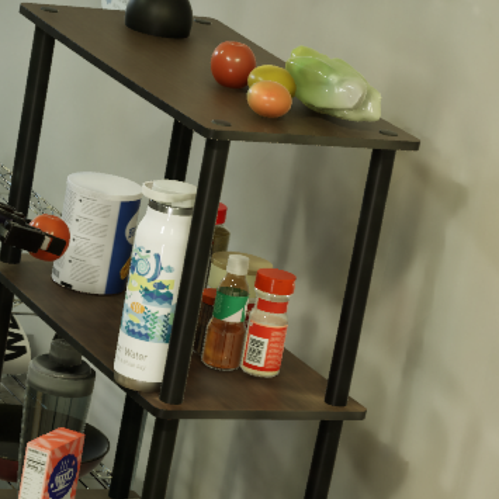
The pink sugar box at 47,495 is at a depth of 13 feet.
